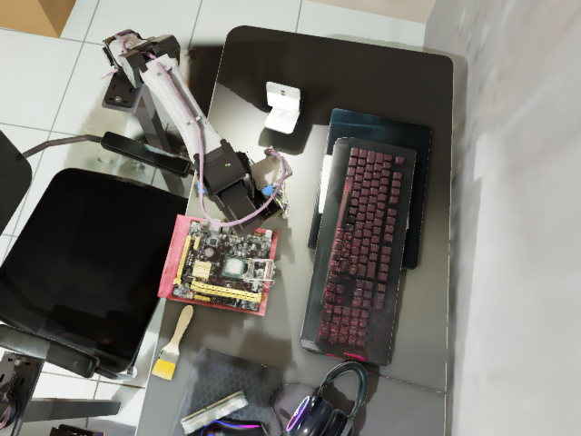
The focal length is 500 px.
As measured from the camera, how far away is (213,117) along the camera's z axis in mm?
1224

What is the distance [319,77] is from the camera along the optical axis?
128.2 cm

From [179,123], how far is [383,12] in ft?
5.860

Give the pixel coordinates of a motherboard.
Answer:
(199, 254)

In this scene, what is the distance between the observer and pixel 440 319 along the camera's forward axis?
108.1 cm

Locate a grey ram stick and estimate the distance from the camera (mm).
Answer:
[203, 415], 979 mm

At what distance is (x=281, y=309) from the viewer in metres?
1.069

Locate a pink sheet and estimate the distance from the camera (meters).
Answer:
[181, 228], 1.116 meters

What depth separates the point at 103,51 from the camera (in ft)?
3.633

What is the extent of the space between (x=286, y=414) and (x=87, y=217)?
84.9cm

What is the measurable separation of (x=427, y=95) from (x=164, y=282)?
2.621 ft

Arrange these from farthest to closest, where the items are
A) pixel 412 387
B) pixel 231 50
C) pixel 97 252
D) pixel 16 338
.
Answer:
pixel 97 252 > pixel 231 50 > pixel 16 338 > pixel 412 387

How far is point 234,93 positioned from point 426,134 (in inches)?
19.15

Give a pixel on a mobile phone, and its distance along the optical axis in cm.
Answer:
(277, 97), 110.8 cm

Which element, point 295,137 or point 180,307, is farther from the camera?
point 295,137

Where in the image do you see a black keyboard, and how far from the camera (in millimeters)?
(344, 299), 1047 millimeters

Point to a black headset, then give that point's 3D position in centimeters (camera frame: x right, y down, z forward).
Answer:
(317, 417), at (5.0, 36.9, 92.0)

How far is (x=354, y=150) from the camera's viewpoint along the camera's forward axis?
3.691 feet

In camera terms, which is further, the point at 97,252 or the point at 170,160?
the point at 97,252

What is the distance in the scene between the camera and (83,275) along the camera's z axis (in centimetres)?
140.4

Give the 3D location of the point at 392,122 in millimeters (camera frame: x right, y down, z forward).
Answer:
(251, -235, 1219)

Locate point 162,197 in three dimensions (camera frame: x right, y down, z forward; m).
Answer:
(-0.385, -0.062, 1.498)

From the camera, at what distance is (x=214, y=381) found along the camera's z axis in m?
1.008
